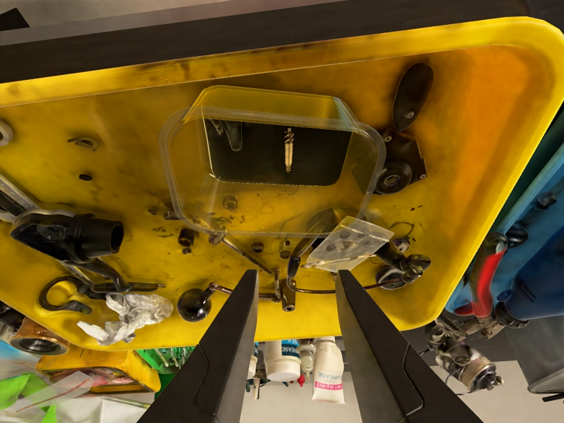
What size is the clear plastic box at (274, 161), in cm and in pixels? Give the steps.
Real size ≈ 10.8 cm
Edge pixels: (161, 158), (383, 165)
Apparent size = √((383 - 161)² + (165 - 158)²) = 222 px
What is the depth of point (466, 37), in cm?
11.2
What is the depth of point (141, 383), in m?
0.40
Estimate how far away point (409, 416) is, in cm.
6.3
